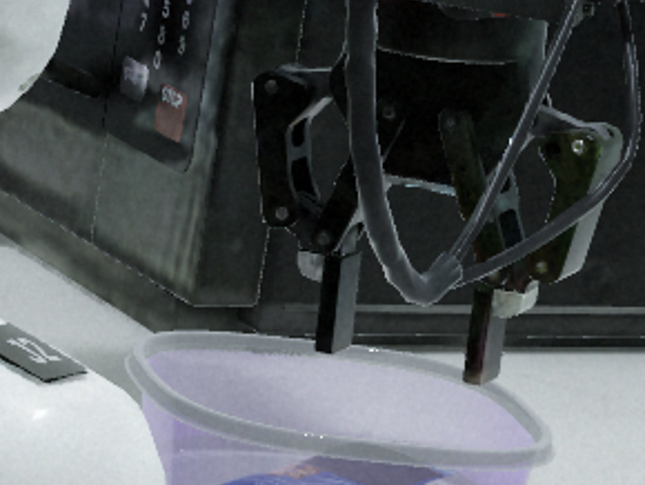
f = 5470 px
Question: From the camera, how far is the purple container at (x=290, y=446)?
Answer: 2.09 m

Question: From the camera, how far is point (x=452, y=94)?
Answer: 2.02 m

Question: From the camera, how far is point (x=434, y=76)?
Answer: 2.02 m

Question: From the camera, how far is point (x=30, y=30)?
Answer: 1.43 m

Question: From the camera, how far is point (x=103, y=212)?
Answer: 2.45 m

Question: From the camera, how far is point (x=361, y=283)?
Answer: 2.41 m

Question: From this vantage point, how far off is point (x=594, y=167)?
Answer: 2.00 m

